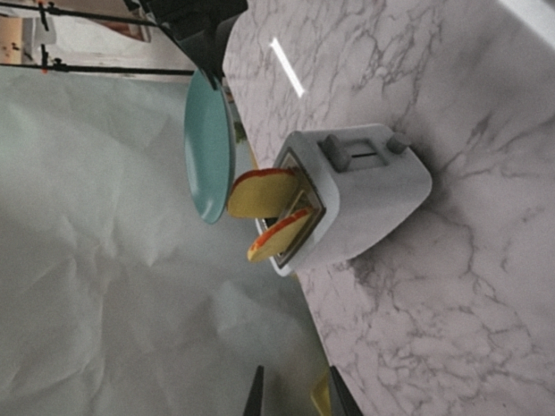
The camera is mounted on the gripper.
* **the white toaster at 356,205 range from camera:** 28 centimetres
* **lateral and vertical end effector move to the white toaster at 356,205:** right by 8 centimetres, then up by 6 centimetres
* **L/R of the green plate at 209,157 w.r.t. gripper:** left
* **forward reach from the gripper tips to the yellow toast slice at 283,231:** 19 centimetres
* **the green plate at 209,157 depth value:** 35 centimetres
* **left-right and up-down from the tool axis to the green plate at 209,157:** left by 9 centimetres, then up by 11 centimetres
